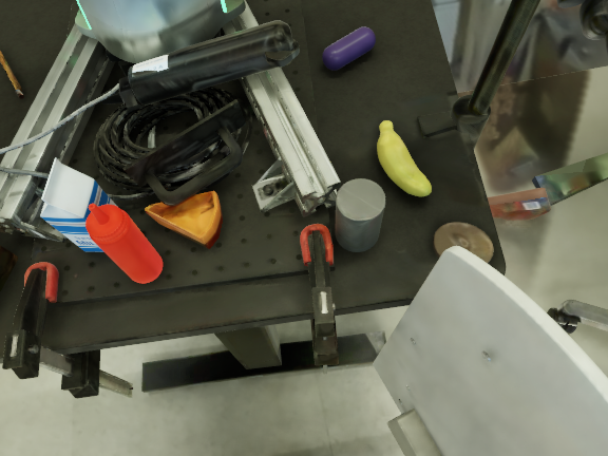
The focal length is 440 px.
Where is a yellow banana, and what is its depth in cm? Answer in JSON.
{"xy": [404, 165], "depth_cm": 43.7}
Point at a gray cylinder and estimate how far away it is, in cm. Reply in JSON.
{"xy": [360, 228], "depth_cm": 39.0}
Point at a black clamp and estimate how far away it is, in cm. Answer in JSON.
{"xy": [77, 375], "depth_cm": 45.2}
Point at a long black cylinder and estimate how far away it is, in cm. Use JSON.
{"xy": [273, 40], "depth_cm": 42.0}
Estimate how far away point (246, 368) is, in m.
1.067
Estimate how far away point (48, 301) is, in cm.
41.3
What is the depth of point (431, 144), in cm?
48.0
